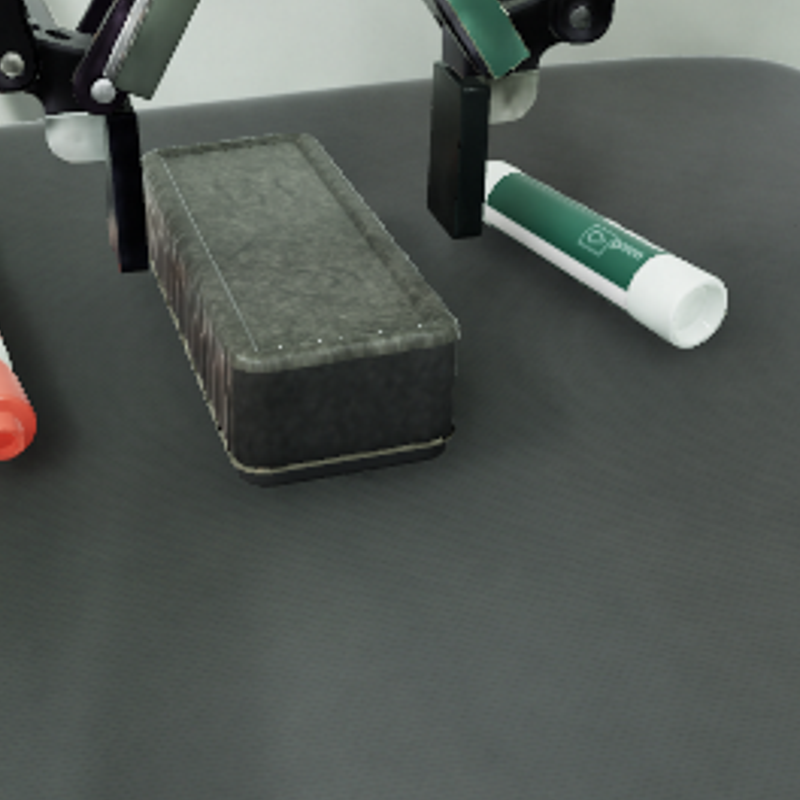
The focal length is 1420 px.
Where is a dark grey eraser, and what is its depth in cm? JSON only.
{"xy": [286, 259], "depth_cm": 32.9}
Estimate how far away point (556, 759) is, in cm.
22.6
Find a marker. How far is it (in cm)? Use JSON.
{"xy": [680, 313], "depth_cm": 34.9}
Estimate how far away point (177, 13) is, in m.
0.28
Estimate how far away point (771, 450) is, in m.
0.31
